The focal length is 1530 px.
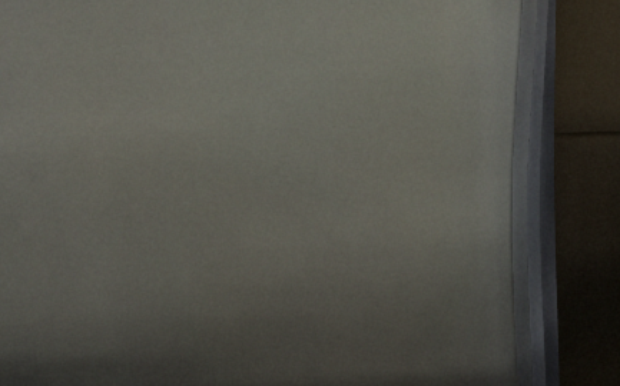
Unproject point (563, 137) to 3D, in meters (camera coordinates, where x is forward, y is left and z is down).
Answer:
(0.254, -0.042, -0.009)

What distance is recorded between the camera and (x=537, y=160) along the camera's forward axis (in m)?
0.194

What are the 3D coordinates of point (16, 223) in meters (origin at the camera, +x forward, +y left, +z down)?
(0.184, 0.035, 0.004)

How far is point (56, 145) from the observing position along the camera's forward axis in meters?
0.181

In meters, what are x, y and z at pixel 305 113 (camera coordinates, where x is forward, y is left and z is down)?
(0.180, 0.000, -0.009)

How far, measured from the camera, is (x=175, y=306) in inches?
7.35

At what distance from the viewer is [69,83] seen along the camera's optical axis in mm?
179

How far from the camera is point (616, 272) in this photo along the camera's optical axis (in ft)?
0.856

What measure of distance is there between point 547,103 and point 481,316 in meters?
0.035

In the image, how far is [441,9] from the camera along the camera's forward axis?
0.580ft

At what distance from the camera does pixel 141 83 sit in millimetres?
179

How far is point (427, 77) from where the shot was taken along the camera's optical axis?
0.179 meters

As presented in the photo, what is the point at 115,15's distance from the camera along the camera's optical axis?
0.176 m
